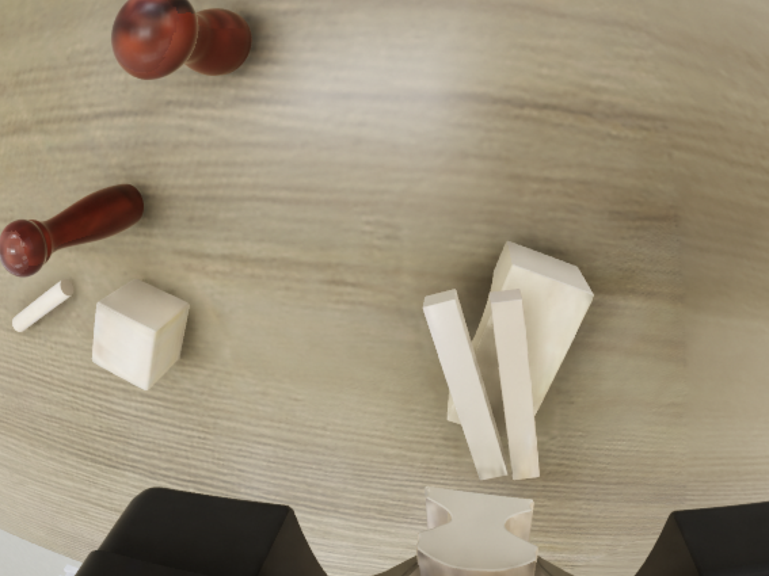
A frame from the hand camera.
> Distance and direction, both horizontal and vertical, from the gripper's aim to the wooden stick located at (517,403) (meters)?
right: 0.013; up: 0.035
> How far forward along the tool axis does the light wooden cube located at (145,348) sit relative to the gripper's fingertips (meters)?
0.046
> lateral delta fingertips to the light wooden dowel
Measure in meters.
left: 0.210
> Operator check: the light wooden cube located at (145,348) left or right of TCP?
left
> Should the gripper go up or down in the onboard camera view so it's aimed squarely at the light wooden dowel?
up
